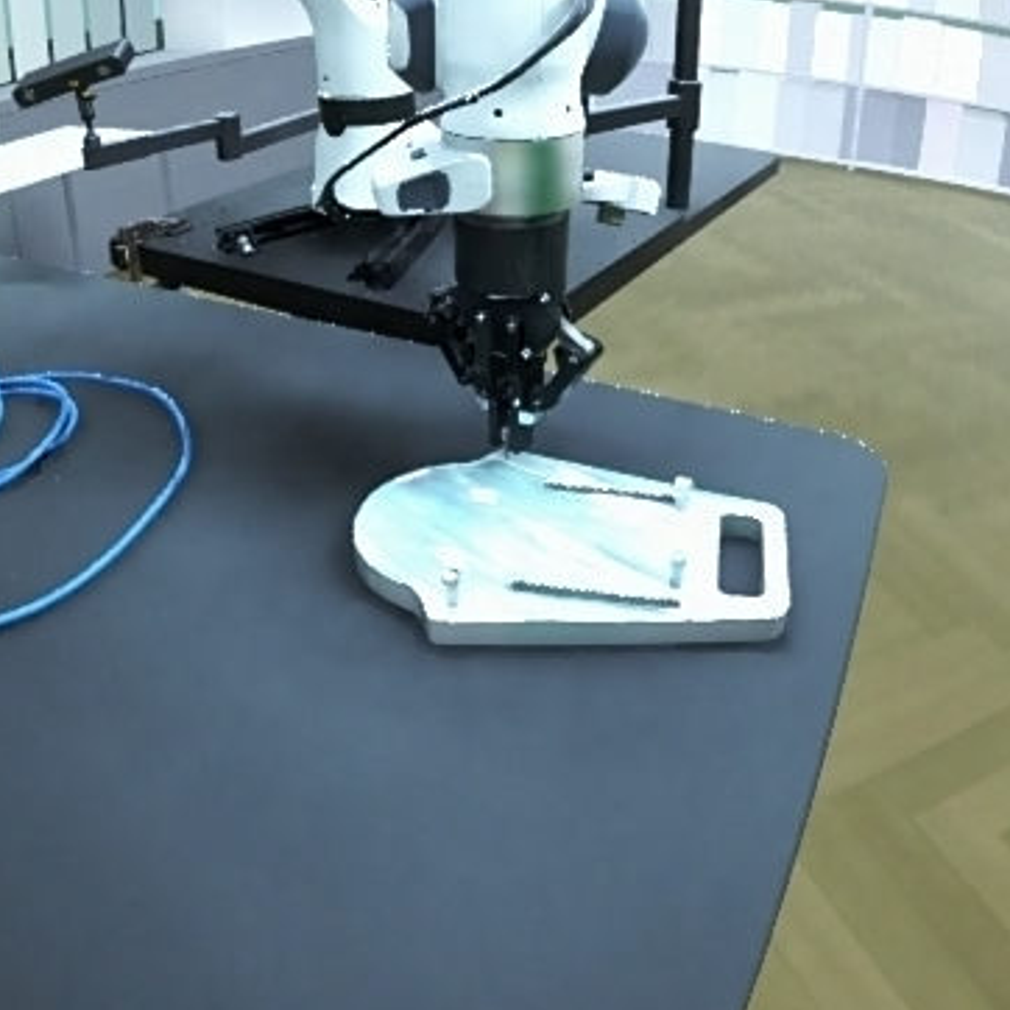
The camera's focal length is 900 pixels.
The picture puts the blue cable at column 43, row 450 at a depth of 0.642 m.
The longest side of the pale green board at column 537, row 584 is approximately 0.281 m.
